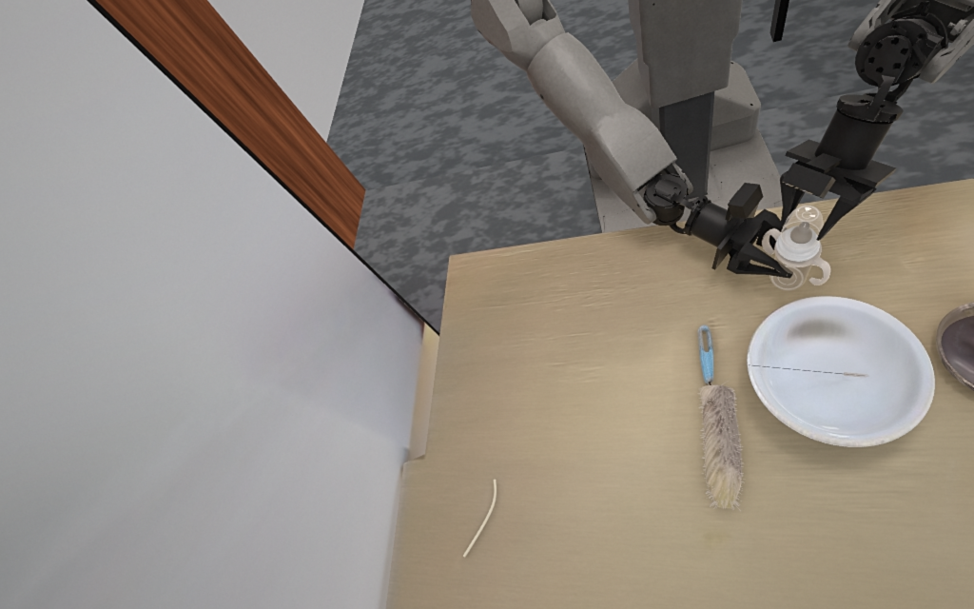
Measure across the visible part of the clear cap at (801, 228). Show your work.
Actual size ≈ 5.8 cm
Opposite edges: (796, 249), (808, 205)
Apparent size = √((808 - 796)² + (249 - 205)²) = 46 px
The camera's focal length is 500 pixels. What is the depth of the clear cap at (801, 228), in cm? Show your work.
Distance from the camera = focal length · actual size / apparent size = 500 · 5.8 / 46 = 63.0 cm
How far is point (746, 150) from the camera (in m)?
1.439
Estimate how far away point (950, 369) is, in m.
0.622
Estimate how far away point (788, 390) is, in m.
0.685
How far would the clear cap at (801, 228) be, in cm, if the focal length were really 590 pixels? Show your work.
Distance from the camera = focal length · actual size / apparent size = 590 · 5.8 / 46 = 74.4 cm
